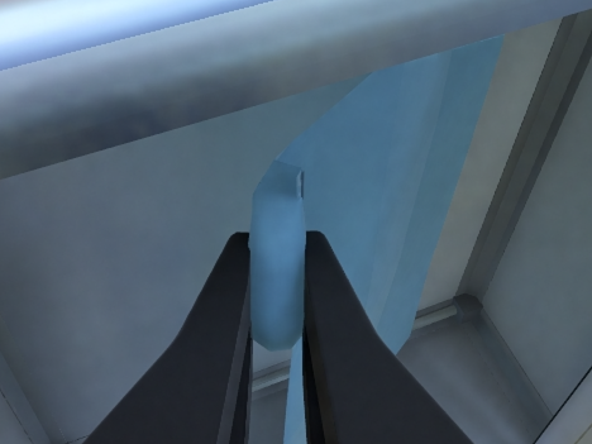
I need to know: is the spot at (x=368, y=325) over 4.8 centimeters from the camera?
Yes.
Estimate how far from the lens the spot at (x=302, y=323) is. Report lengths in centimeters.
13.1 centimeters.
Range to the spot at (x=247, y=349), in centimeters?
12.6 centimeters.
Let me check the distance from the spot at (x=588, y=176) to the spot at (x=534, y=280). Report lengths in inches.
2.4 inches.
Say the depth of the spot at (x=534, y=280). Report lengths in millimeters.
308 millimeters.
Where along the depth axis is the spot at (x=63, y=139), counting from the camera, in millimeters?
71 millimeters.
